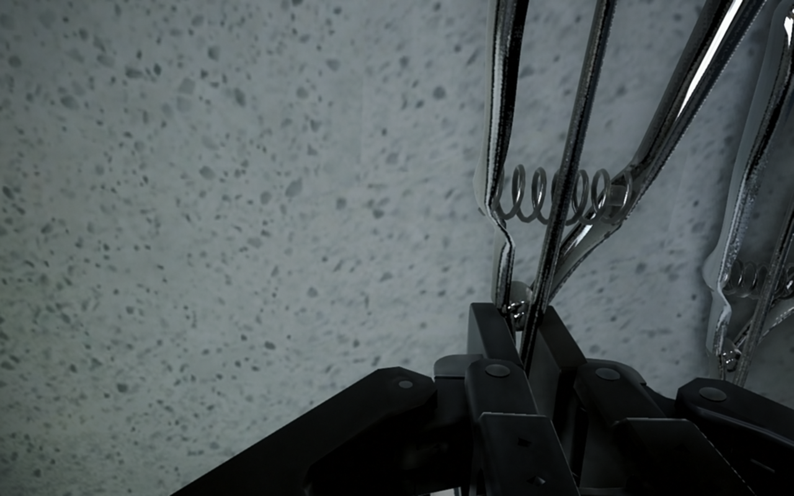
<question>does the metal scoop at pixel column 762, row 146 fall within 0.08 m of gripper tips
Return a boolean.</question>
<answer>false</answer>
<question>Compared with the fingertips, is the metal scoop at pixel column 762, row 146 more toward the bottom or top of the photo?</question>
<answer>top</answer>
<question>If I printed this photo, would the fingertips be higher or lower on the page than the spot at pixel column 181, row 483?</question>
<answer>higher</answer>
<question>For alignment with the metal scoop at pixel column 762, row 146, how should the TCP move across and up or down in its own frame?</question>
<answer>right: 0.081 m, then up: 0.047 m</answer>
